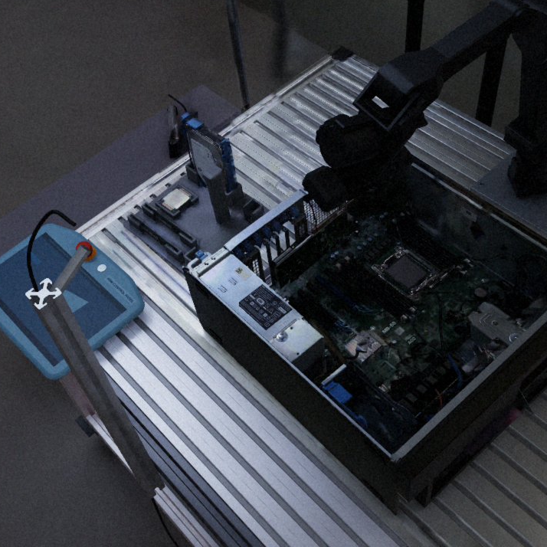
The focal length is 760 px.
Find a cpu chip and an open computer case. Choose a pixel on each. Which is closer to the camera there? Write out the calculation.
Cpu chip: pixel (178, 198), depth ≈ 148.2 cm
Open computer case: pixel (468, 280), depth ≈ 127.5 cm
Compare the depths: 127.5 < 148.2
Answer: open computer case
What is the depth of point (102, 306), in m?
1.33
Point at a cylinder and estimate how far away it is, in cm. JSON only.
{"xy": [174, 115], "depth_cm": 206.8}
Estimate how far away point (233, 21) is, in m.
1.81
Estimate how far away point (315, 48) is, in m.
2.79
